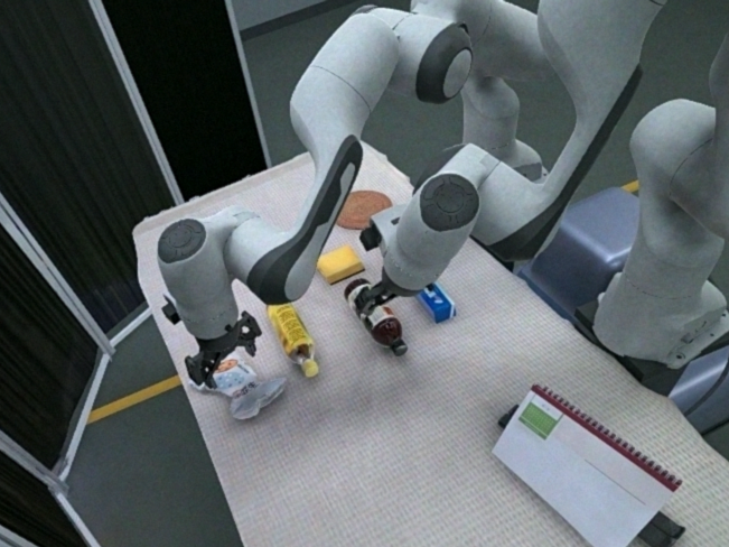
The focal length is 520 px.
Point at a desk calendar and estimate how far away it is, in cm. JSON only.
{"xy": [573, 448], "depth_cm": 71.6}
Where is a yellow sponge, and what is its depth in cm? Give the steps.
Position in the image: (345, 259)
Endpoints: (321, 273), (358, 256)
Size in the image = sqrt((358 - 321)^2 + (273 - 256)^2) = 41 px
Physical size ≈ 9.2 cm
Distance from the camera = focal length * physical size / size in the image = 520 * 9.2 / 41 = 116.7 cm
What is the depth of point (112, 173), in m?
1.847
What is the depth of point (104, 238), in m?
1.925
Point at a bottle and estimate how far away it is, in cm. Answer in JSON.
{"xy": [302, 351], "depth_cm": 99.9}
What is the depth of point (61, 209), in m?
1.757
